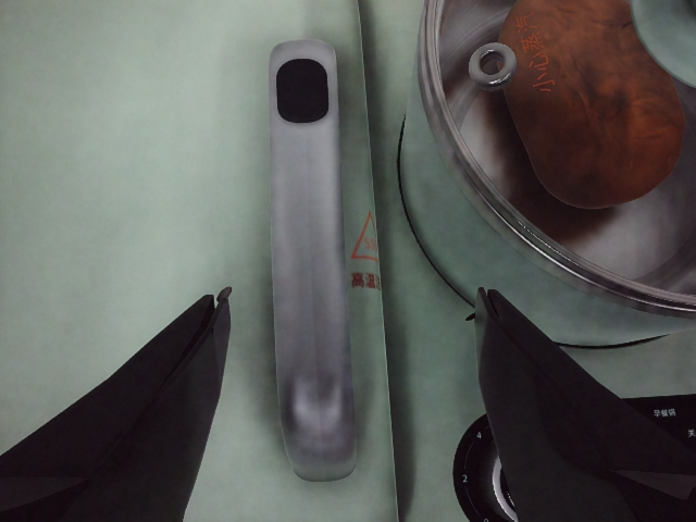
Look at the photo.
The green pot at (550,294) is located 83 mm from the end effector's fingertips.
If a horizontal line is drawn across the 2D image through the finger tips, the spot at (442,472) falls below it.
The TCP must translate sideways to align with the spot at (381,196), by 13 mm to the right.
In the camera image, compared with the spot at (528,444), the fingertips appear higher.
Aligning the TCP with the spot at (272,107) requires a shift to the left.
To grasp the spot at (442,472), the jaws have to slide right.
